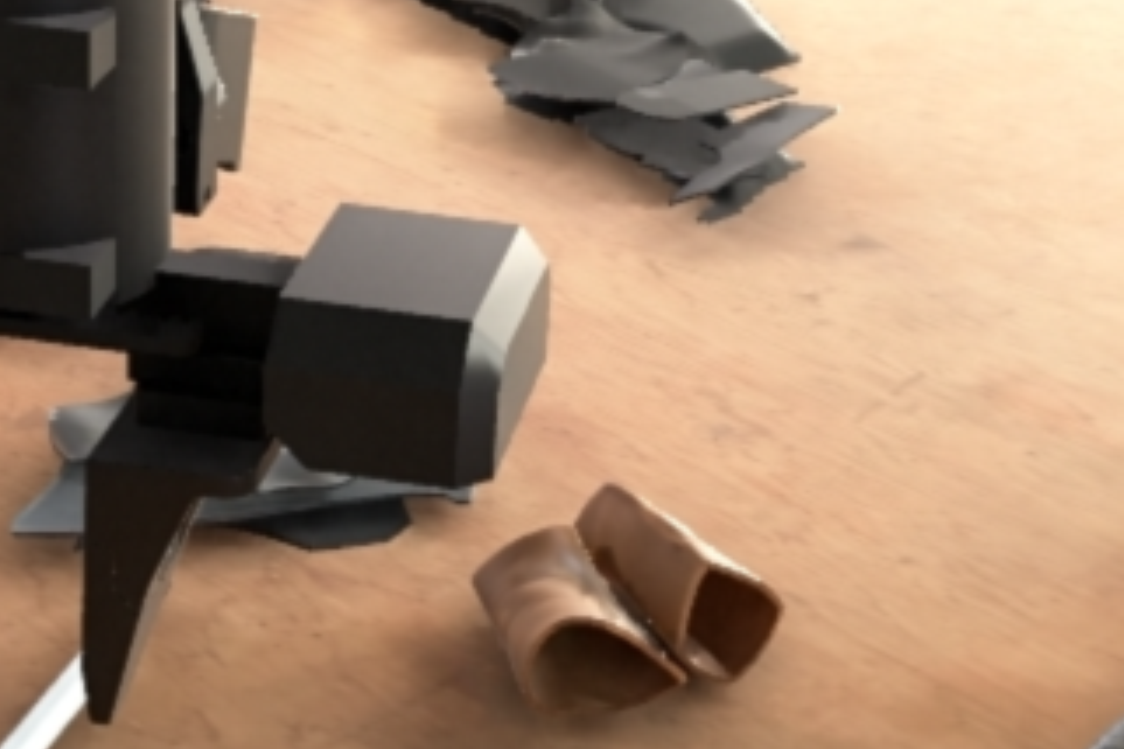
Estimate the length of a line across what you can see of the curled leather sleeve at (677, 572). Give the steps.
Physical size ~ 2.2 cm
Edge pixels: (645, 619), (700, 541)
Size in the image = sqrt((700 - 645)**2 + (619 - 541)**2) = 95 px
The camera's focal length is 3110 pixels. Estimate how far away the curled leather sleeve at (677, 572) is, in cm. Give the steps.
Depth = focal length * physical size / size in the image = 3110 * 2.2 / 95 = 72.0 cm
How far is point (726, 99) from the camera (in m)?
0.994
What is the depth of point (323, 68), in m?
1.048
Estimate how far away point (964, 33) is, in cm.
112.8
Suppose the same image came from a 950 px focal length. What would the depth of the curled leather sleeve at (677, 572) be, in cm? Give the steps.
Depth = focal length * physical size / size in the image = 950 * 2.2 / 95 = 22.0 cm
